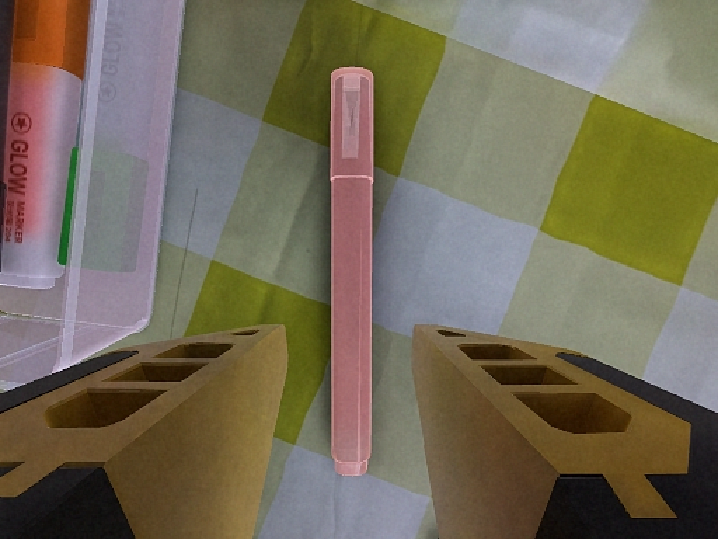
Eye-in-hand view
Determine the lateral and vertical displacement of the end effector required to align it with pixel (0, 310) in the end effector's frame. left: 13.1cm and down: 1.1cm
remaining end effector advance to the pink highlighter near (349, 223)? 3.3cm
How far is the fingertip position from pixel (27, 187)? 12.0cm
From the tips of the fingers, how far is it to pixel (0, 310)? 13.5cm
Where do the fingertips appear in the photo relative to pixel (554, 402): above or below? above
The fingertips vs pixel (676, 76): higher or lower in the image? lower
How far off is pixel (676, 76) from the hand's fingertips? 13.6cm
